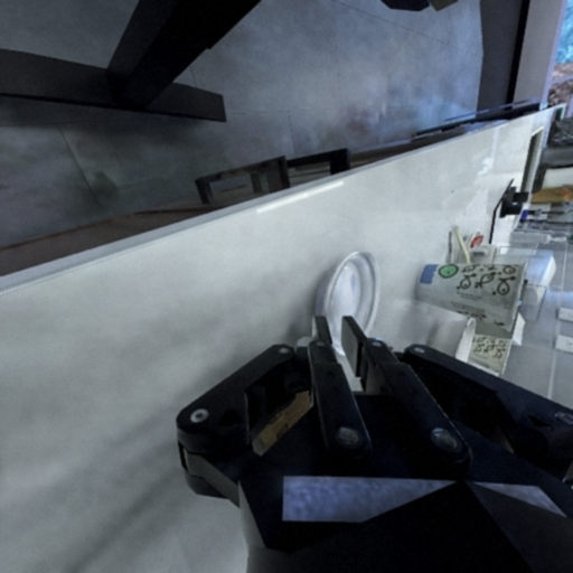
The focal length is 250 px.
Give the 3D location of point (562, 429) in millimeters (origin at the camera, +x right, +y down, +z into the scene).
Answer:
(82, 42, 73)

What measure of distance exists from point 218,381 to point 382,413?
10.2 centimetres

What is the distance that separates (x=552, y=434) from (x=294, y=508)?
0.254 feet

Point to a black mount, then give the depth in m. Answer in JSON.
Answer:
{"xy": [507, 208], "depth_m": 0.782}

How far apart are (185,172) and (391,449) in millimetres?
1057

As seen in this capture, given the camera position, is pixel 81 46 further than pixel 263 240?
Yes

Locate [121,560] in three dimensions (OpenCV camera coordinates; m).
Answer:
(-0.087, 0.143, 0.130)

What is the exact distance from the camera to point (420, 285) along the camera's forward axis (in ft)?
1.200

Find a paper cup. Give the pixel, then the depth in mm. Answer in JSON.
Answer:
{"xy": [496, 290], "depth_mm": 298}

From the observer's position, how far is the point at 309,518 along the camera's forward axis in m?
0.052

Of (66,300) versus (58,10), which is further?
(58,10)

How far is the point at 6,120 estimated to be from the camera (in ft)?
2.008

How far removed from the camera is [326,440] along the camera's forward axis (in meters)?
0.067

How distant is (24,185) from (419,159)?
92.6 centimetres

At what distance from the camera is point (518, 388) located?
0.297 feet

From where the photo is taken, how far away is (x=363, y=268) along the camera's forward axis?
23.8 cm

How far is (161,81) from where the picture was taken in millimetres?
548

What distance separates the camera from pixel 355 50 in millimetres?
1452

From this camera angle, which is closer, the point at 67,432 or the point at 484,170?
the point at 67,432
